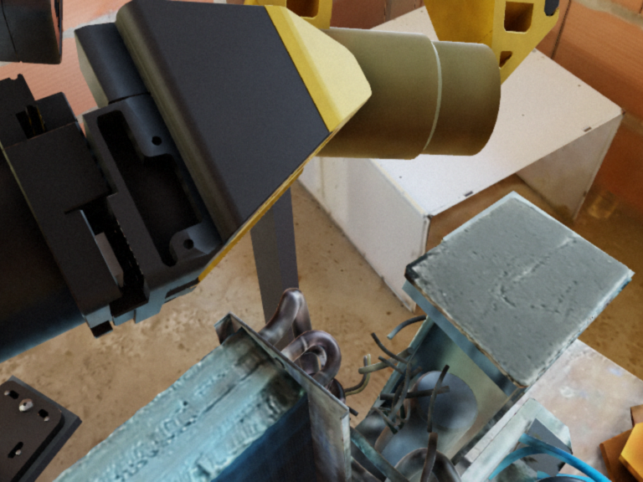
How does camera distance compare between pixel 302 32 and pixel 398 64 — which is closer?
pixel 302 32

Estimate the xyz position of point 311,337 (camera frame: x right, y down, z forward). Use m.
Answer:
(-0.005, 0.047, 0.323)

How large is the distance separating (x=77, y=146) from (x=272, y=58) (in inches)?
2.00

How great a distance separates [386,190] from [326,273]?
1.022ft

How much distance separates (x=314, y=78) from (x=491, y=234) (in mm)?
207

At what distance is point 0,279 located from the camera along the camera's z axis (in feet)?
0.531

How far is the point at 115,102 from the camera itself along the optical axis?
15.1cm

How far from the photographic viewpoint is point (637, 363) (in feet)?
4.468

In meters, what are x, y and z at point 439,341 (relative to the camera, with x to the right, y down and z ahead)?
(0.086, 0.073, 0.485)

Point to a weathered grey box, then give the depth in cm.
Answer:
(469, 361), 47.1 cm

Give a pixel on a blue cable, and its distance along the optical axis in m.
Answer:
(585, 469), 0.377 m

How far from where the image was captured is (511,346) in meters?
0.298

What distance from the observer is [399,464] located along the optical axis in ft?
1.248

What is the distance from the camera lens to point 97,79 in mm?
151

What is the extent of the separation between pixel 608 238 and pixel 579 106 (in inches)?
15.36

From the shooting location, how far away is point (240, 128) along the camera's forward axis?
0.502ft

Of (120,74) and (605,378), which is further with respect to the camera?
(605,378)

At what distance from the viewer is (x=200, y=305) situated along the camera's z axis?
1.454 meters

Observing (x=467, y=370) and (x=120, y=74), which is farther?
(x=467, y=370)
